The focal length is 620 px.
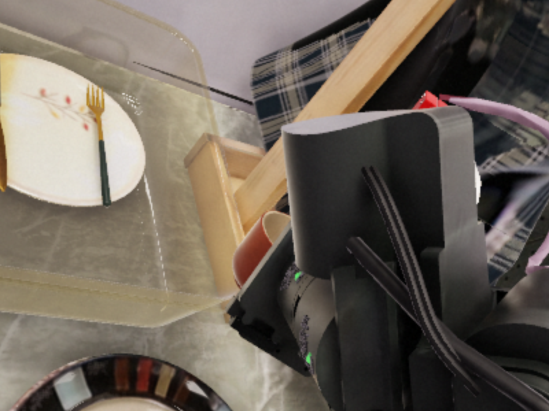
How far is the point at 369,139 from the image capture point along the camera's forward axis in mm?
221

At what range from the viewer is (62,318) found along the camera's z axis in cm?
55.4

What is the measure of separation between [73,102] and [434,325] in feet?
2.017

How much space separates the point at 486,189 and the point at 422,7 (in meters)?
0.178

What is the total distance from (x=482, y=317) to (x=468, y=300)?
0.018m

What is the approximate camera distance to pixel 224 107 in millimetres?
925

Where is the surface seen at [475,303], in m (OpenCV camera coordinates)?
(0.079, 0.038, 0.241)

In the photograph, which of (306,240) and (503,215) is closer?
(306,240)

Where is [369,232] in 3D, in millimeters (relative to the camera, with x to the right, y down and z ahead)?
(35, 10, 226)

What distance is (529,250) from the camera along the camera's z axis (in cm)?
67.4

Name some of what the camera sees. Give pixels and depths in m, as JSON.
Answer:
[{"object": "fork", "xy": [104, 199], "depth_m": 0.634}]

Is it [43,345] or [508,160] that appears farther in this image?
[43,345]

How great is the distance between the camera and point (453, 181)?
0.727ft

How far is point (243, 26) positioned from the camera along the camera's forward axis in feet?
2.864

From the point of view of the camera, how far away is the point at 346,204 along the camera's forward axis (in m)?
0.225

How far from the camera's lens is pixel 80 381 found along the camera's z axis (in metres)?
0.501

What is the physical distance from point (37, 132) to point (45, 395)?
29.6cm
